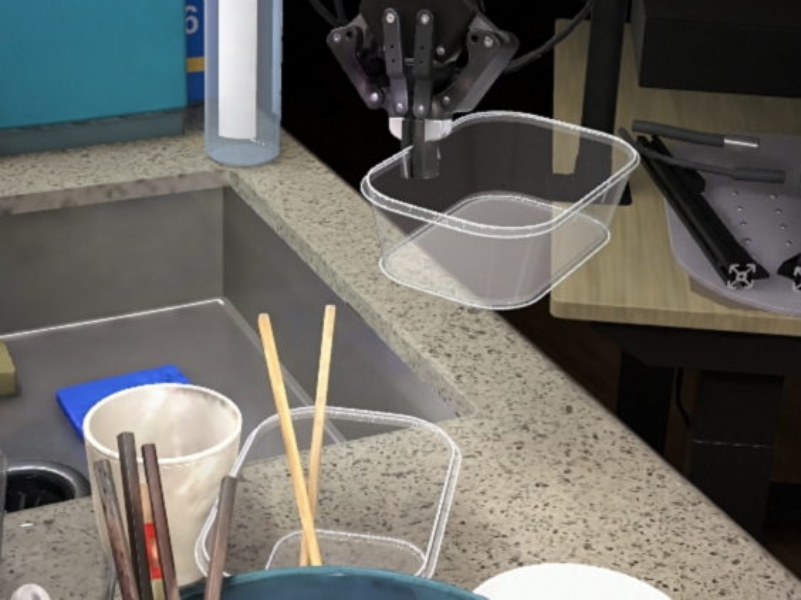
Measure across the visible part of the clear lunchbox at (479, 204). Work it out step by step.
Physical span ≈ 16.8 cm
Edges: (366, 174), (609, 238)
Apparent span = √((609 - 366)² + (238 - 174)²) = 251 px
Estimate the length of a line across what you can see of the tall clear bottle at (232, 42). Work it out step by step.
Physical span ≈ 7.3 cm
Edges: (204, 42), (280, 42)
Apparent span = 280 - 204 = 76 px
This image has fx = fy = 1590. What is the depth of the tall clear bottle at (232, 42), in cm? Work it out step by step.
Depth = focal length × physical span / apparent span = 1590 × 7.3 / 76 = 152.7 cm
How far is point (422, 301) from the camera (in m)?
1.311
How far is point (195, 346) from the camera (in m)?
1.544
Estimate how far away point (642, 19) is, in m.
1.998
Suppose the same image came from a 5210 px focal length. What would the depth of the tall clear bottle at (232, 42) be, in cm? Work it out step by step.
Depth = focal length × physical span / apparent span = 5210 × 7.3 / 76 = 500.4 cm
